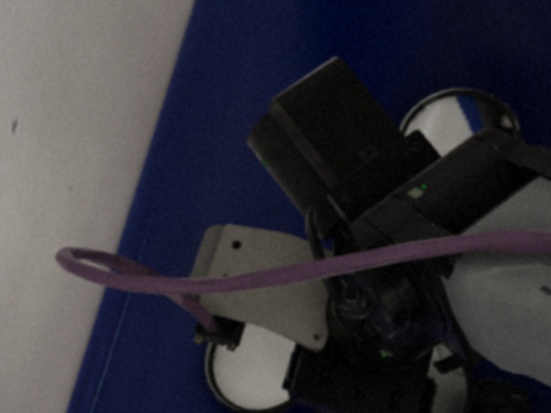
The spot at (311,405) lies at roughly 602 mm from the camera.
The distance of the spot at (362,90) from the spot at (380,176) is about 39 mm.
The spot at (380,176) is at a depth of 511 mm.
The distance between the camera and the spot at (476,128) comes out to 767 mm.
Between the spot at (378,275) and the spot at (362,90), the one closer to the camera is the spot at (378,275).
